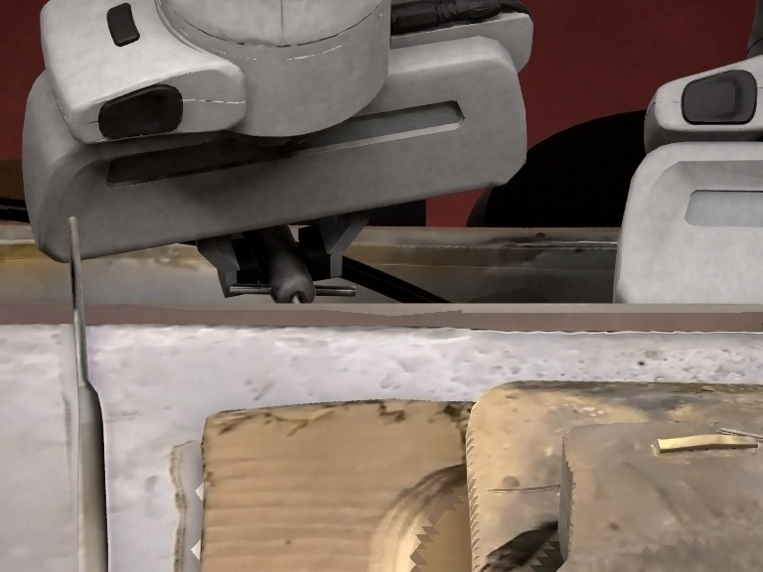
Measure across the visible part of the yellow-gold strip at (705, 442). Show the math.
Real size ≈ 2.9 cm
Endpoints: (657, 445), (756, 439)
Size in pixels = √((756 - 657)² + (445 - 439)²) = 99 px
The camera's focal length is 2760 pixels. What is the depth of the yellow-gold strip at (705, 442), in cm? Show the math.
Depth = focal length × real size / size in pixels = 2760 × 2.9 / 99 = 80.8 cm
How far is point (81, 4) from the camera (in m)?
1.046
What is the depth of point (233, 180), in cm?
108.0
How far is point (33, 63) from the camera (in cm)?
289.0
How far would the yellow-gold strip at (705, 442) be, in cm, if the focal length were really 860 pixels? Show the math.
Depth = focal length × real size / size in pixels = 860 × 2.9 / 99 = 25.2 cm
